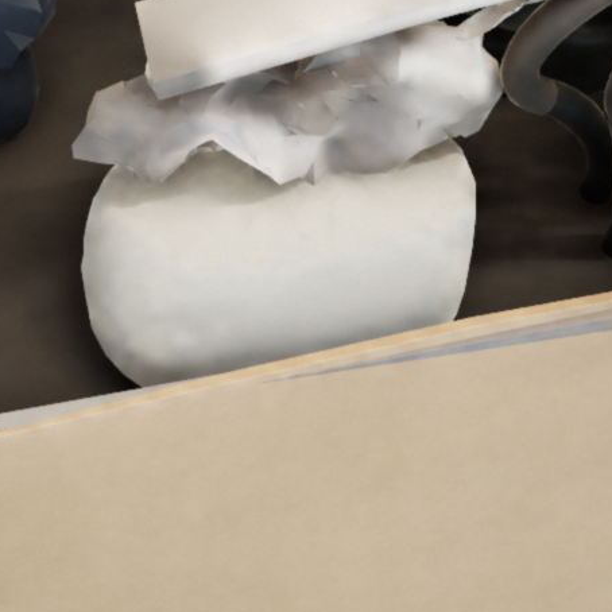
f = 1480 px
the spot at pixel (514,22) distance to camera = 0.290 metres
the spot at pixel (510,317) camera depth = 0.244 metres
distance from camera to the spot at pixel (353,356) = 0.240 metres
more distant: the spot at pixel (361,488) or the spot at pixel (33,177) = The spot at pixel (33,177)
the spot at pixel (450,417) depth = 0.251 metres
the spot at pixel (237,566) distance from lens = 0.257 metres
